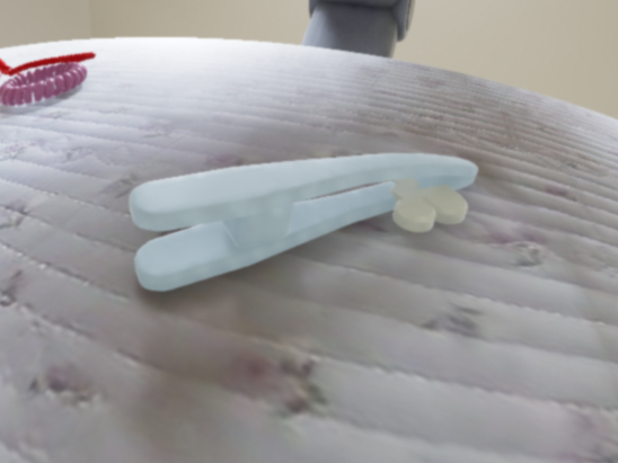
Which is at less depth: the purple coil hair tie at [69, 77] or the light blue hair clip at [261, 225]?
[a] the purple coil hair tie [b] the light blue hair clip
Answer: [b]
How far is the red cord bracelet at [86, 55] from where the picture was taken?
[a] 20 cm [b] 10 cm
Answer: [a]
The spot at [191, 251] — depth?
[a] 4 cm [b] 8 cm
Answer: [b]
